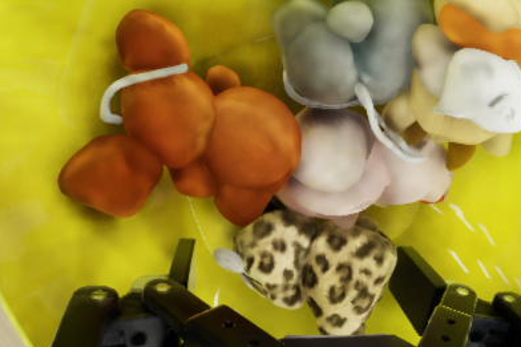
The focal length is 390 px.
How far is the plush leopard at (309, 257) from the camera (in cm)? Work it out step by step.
True size ≈ 3.9 cm
Opposite edges: (279, 307), (333, 220)
Size in the image = √((333 − 279)² + (307 − 220)²) = 102 px
Distance from the camera = focal length × true size ÷ size in the image = 390 × 3.9 ÷ 102 = 14.9 cm
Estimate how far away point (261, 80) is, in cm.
14.9
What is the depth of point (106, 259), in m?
0.141
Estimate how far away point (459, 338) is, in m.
0.086
